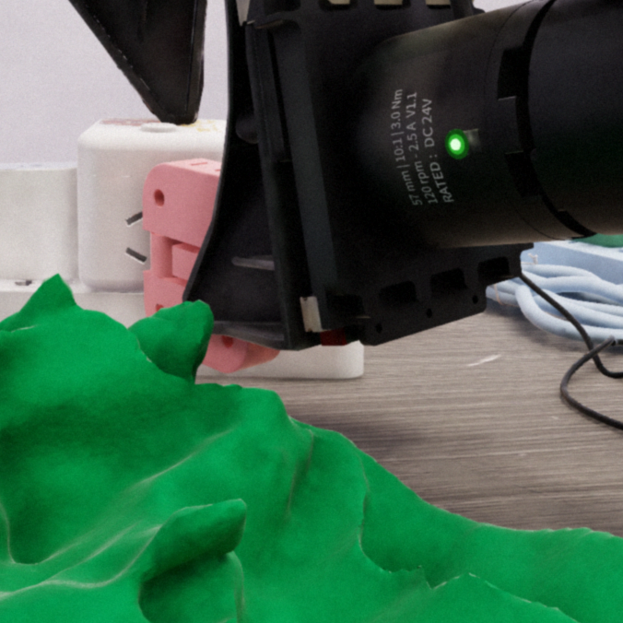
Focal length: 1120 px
Query: Tell me how far into the scene the spot at (578, 517) sits, measured from the camera. In cm, please.
Result: 28.2
Query: Estimate the distance between the camera and the spot at (453, 532). In cm, please.
Result: 21.9
Query: Out of the spot at (109, 240) and the spot at (26, 593), which is closer in?
Result: spot at (26, 593)
Query: Distance of the spot at (139, 397) from the lens in cm?
Result: 22.4
Query: Depth estimate for the spot at (9, 185), please. In cm, please.
Result: 42.1
